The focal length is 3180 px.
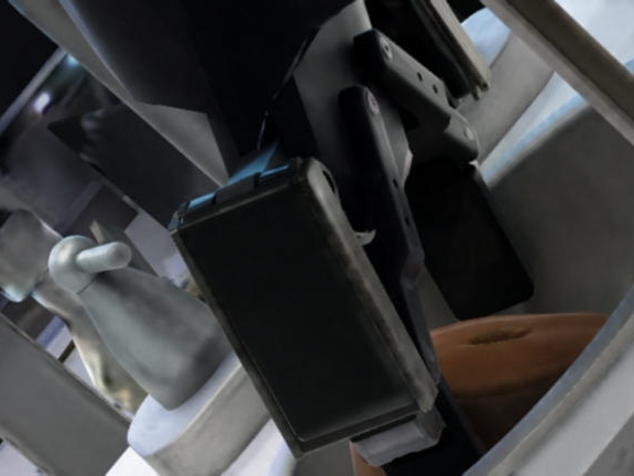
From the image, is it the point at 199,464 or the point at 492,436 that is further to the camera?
the point at 199,464

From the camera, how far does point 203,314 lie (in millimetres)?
845

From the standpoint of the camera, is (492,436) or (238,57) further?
(492,436)

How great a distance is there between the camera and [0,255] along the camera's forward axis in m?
2.323

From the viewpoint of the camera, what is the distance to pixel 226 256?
2.163ft

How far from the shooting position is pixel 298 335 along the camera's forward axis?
26.10 inches

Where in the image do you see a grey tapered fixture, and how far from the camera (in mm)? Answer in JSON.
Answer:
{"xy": [154, 354], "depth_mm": 839}

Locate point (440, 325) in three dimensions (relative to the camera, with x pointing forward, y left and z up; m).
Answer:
(0.812, -0.032, -0.022)

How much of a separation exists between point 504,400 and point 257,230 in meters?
0.093

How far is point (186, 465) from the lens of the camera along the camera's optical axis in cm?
83.2

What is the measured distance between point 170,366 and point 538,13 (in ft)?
1.458

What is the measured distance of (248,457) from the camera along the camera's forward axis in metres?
0.823

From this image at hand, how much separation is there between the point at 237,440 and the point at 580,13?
5.87 inches

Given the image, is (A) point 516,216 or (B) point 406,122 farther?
(A) point 516,216

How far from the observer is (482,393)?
0.721 metres

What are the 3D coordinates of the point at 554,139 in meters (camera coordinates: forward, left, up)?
(0.797, -0.059, 0.025)

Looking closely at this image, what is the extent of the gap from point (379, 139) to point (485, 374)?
6.4 centimetres

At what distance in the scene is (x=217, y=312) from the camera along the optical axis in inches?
26.19
